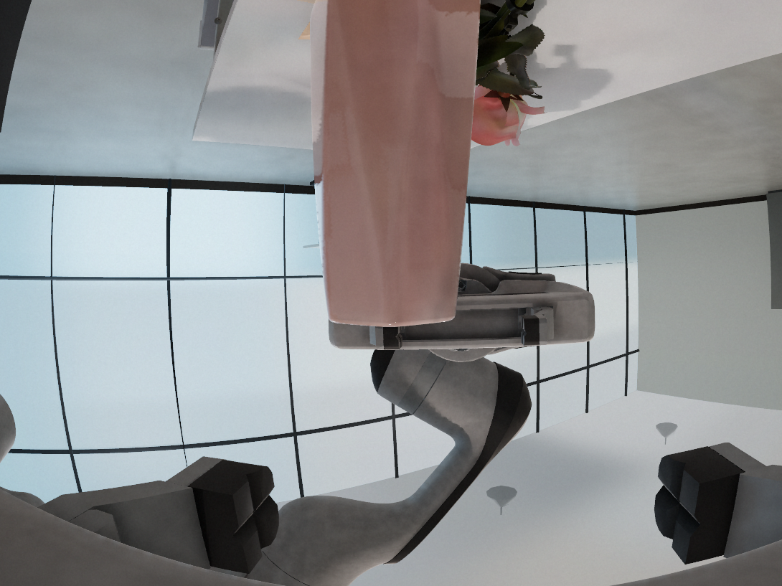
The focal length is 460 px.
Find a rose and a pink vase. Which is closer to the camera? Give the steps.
Rose: pixel (494, 105), depth ≈ 37.8 cm
Pink vase: pixel (411, 174), depth ≈ 18.9 cm
Comparison: 18.9 < 37.8
Answer: pink vase
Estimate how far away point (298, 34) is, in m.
0.31
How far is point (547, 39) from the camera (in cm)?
33.4
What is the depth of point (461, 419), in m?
0.44
